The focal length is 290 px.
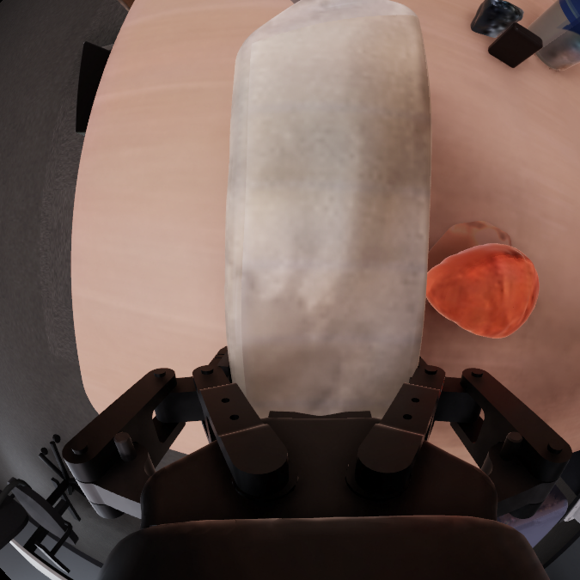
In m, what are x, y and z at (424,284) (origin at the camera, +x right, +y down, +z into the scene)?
(0.050, -0.002, 0.099)

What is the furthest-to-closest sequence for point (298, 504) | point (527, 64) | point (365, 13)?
point (527, 64), point (365, 13), point (298, 504)

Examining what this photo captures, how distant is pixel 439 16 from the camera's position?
14.6cm

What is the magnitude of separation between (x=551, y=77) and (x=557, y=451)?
0.34 meters

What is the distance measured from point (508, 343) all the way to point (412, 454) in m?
0.23

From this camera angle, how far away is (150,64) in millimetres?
177

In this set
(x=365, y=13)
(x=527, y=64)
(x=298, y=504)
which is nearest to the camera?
(x=298, y=504)

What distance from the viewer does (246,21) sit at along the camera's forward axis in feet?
0.54

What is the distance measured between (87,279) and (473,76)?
389mm

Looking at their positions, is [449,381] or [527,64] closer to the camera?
[449,381]

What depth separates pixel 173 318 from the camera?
0.723 ft

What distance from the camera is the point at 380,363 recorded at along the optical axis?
4.18 inches

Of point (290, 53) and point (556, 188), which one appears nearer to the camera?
point (290, 53)

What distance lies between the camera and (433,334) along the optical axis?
0.678 ft

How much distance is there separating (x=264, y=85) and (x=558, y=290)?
0.970 ft

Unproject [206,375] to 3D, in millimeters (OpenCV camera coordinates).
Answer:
(-32, 32, 102)

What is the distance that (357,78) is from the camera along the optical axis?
7.9 centimetres

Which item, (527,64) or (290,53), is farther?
(527,64)

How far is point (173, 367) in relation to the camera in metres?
0.23

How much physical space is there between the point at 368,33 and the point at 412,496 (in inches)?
5.62

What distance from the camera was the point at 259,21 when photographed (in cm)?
16.4

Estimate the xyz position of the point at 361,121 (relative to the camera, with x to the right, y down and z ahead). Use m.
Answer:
(0.024, -0.058, 0.084)

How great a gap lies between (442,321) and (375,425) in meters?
0.17
